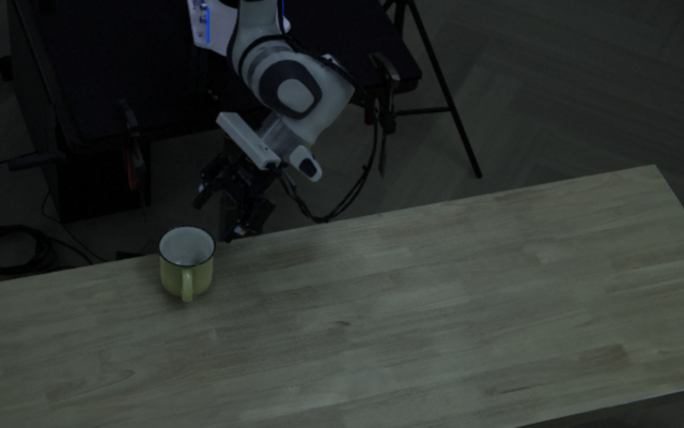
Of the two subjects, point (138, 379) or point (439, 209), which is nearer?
point (138, 379)

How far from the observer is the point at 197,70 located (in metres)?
2.94

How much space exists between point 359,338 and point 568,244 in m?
0.45

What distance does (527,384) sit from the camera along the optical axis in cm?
261.8

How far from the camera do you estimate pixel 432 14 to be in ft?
14.57

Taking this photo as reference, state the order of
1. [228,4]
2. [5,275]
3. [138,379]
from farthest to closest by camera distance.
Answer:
1. [5,275]
2. [228,4]
3. [138,379]

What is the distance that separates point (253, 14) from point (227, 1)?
0.31 m

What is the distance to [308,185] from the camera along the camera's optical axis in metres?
3.92

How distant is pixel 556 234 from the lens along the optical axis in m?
2.87

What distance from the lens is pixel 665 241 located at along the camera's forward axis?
288.1cm

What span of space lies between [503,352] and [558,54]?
1.85 meters

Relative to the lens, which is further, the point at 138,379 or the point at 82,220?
the point at 82,220

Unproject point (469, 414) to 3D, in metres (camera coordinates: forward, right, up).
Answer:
(2.564, 0.205, -0.322)

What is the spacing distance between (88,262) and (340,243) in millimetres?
1043

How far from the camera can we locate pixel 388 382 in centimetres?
259.8

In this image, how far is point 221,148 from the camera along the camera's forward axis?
13.080 ft

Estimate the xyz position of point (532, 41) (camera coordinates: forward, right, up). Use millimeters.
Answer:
(4392, 525, 475)
